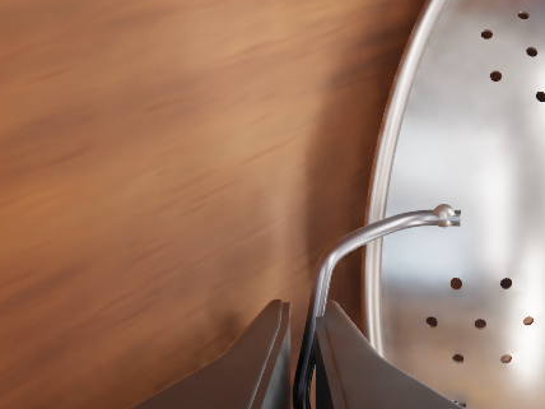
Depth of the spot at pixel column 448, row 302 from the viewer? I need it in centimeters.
Approximately 15.2cm.
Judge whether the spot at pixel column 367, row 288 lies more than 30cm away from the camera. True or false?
false
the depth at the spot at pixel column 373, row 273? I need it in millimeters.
Estimated at 151mm.
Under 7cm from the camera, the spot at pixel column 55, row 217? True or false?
false
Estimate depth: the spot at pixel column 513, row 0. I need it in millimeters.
Its depth is about 159mm.
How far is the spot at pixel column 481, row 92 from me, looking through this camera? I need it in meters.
About 0.151m from the camera.
